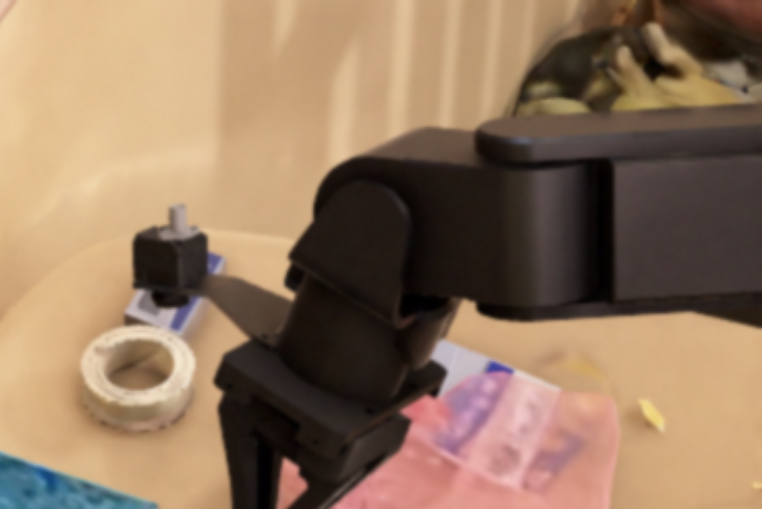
the white spool at (146, 350) width, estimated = 5cm.
